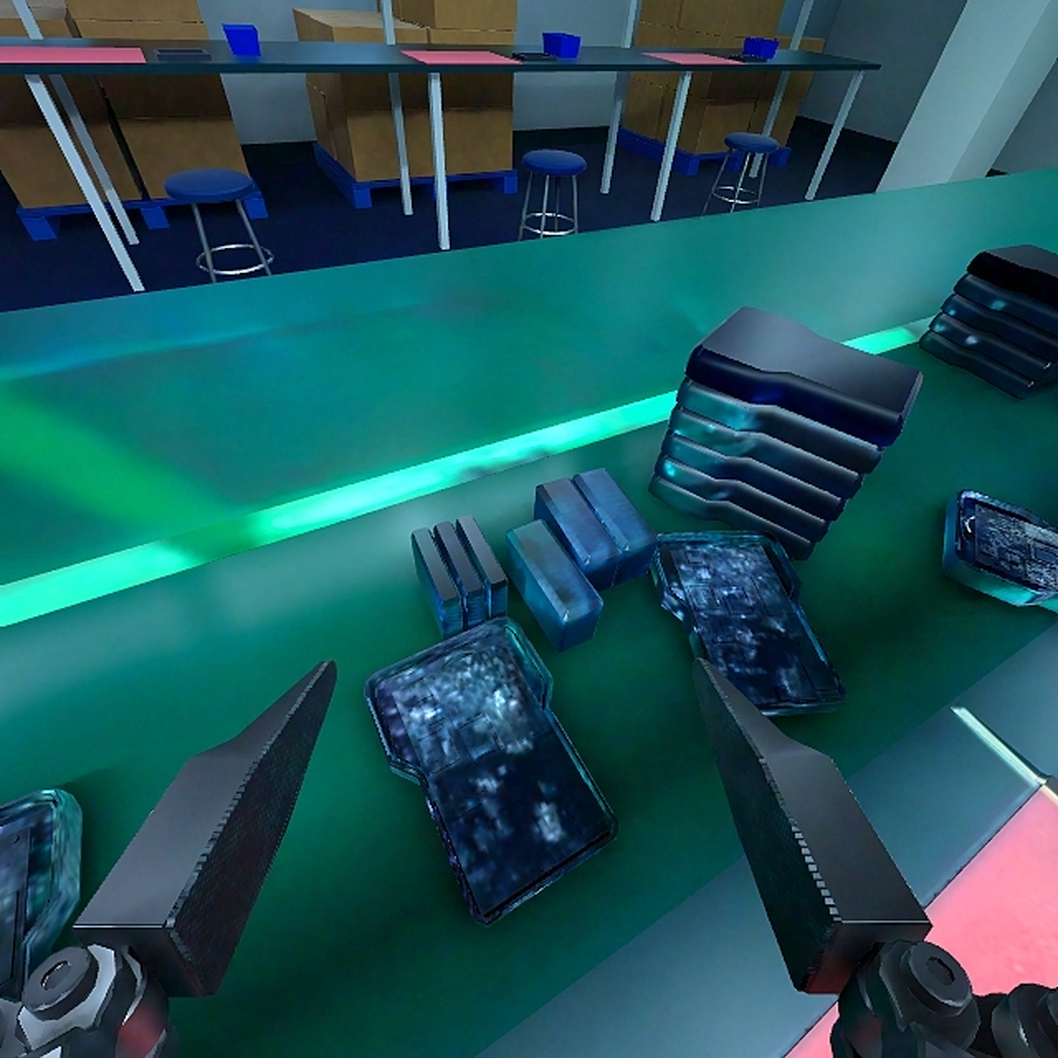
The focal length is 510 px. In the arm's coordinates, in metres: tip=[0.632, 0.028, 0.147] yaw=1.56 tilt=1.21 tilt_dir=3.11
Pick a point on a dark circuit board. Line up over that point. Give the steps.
Dark circuit board: pixel (766, 633)
Spot straight below the gripper: (502, 822)
Gap right in the picture ≈ 0.177 m
Gap up in the picture ≈ 0.118 m
Picture right, in the arm's axes = (cos(yaw), sin(yaw)) = (cos(1.56), sin(1.56)) = (0.011, 1.000)
Picture up, in the arm's axes = (-sin(yaw), cos(yaw)) = (-1.000, 0.011)
Move = gap right · picture right + gap up · picture up = 0.177 · (0.011, 1.000) + 0.118 · (-1.000, 0.011) = (-0.116, 0.178) m
New position = tip + move = (0.632, 0.028) + (-0.116, 0.178) = (0.516, 0.206) m
Distance to move = √((-0.116)² + 0.178²) = 0.212 m
Already lined up (within 0.02 m)? 0.212 ≥ 0.02, so no
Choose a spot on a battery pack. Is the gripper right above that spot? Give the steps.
Battery pack: pixel (571, 595)
Spot straight below the gripper: (502, 822)
Gap right in the picture ≈ 0.039 m
Gap up in the picture ≈ 0.123 m
Picture right, in the arm's axes = (cos(yaw), sin(yaw)) = (cos(1.56), sin(1.56)) = (0.011, 1.000)
Picture up, in the arm's axes = (-sin(yaw), cos(yaw)) = (-1.000, 0.011)
Move = gap right · picture right + gap up · picture up = 0.039 · (0.011, 1.000) + 0.123 · (-1.000, 0.011) = (-0.123, 0.040) m
New position = tip + move = (0.632, 0.028) + (-0.123, 0.040) = (0.509, 0.068) m
Distance to move = √((-0.123)² + 0.040²) = 0.129 m
Lined up (within 0.02 m)? 0.129 ≥ 0.02, so no
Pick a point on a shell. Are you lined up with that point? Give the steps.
Shell: pixel (814, 529)
Spot straight below the gripper: (502, 822)
Gap right in the picture ≈ 0.233 m
Gap up in the picture ≈ 0.201 m
Picture right, in the arm's axes = (cos(yaw), sin(yaw)) = (cos(1.56), sin(1.56)) = (0.011, 1.000)
Picture up, in the arm's axes = (-sin(yaw), cos(yaw)) = (-1.000, 0.011)
Move = gap right · picture right + gap up · picture up = 0.233 · (0.011, 1.000) + 0.201 · (-1.000, 0.011) = (-0.198, 0.235) m
New position = tip + move = (0.632, 0.028) + (-0.198, 0.235) = (0.434, 0.263) m
Distance to move = √((-0.198)² + 0.235²) = 0.307 m
Lined up (within 0.02 m)? 0.307 ≥ 0.02, so no
